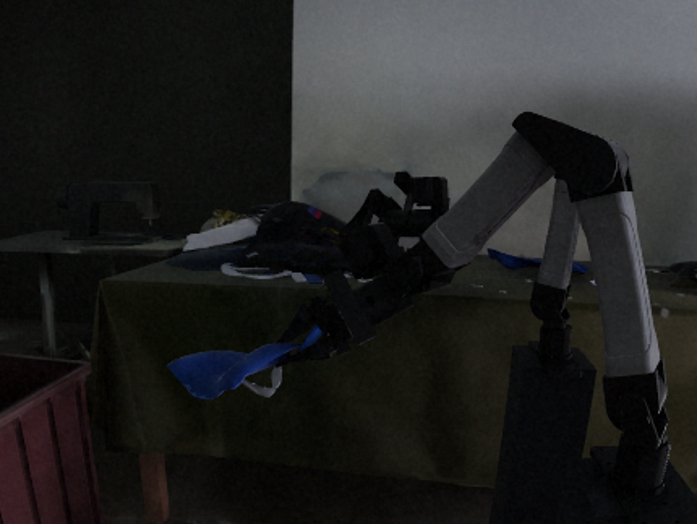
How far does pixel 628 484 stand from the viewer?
0.618 m

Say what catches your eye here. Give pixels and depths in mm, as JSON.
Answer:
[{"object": "blue fabric", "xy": [226, 365], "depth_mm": 836}]

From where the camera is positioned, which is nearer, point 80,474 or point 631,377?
point 631,377

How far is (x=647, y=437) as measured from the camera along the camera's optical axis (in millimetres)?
593

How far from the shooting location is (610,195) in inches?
23.77

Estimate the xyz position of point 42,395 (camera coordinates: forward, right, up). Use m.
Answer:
(1.229, -0.680, -0.290)

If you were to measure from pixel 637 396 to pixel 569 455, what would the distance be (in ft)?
1.811

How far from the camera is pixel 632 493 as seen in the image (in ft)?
2.004

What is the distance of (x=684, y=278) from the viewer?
1.628 m

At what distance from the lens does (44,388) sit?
4.099ft

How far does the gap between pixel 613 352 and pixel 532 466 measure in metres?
0.563

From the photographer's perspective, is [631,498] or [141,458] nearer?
[631,498]

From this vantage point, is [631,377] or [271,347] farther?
[271,347]

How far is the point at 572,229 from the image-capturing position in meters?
1.065

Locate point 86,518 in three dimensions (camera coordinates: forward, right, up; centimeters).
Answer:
(141.7, -68.7, -67.1)

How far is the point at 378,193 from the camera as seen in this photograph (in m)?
1.259

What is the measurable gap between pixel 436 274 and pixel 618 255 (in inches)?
8.84

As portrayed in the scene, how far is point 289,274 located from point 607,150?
1.067m
